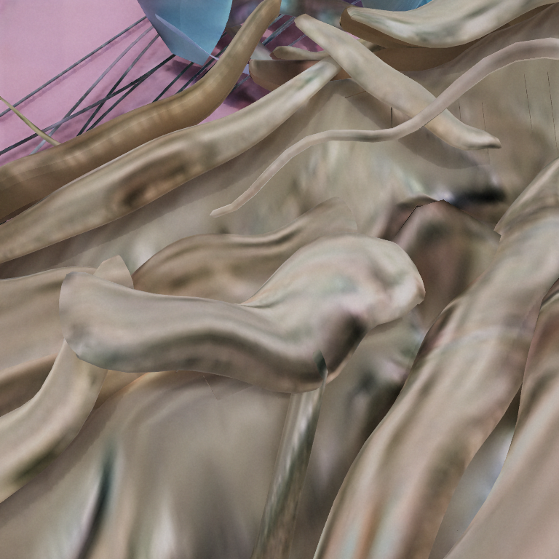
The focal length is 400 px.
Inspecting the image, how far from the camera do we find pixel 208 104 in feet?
0.333

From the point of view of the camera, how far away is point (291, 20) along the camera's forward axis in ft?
0.581

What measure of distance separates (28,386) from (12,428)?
1.2 centimetres

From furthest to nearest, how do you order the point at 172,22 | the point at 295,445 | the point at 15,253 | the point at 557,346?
the point at 172,22 > the point at 15,253 > the point at 295,445 > the point at 557,346

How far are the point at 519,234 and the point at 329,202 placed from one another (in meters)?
0.042

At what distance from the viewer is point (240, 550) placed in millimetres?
71

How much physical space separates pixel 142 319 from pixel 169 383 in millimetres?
23

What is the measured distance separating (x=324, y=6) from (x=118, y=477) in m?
0.159

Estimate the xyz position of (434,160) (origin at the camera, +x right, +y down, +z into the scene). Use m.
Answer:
(0.039, -0.030, 0.100)

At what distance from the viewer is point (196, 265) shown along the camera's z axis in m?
0.087

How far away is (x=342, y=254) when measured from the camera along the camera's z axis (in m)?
0.075

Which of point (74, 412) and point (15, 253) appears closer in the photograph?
point (74, 412)

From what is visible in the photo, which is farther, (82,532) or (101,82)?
(101,82)

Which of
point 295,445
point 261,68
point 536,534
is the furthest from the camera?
point 261,68

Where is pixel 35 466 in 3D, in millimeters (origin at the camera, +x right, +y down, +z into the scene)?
(-40, 30, 64)

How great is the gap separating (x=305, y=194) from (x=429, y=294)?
1.57 inches

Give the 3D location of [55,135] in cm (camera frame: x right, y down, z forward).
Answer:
(-8.2, -5.2, 14.5)

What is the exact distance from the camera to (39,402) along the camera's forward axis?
6.8 centimetres

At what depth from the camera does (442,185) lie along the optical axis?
98 millimetres

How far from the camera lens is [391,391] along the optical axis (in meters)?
0.076

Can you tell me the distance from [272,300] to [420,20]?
0.078 meters

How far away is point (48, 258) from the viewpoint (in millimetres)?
102
